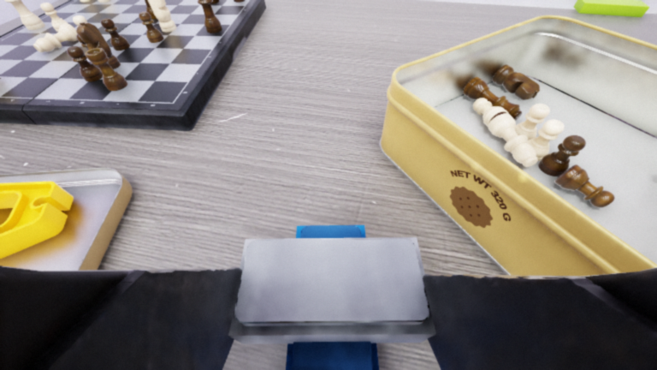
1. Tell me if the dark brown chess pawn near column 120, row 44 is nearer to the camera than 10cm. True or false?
False.
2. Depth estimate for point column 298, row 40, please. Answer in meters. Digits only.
0.330
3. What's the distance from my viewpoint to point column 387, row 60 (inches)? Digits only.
11.6
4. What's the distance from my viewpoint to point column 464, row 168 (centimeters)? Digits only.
14.2
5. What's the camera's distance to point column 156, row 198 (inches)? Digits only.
7.2
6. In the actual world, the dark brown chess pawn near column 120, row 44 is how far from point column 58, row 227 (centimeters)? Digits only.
21.6
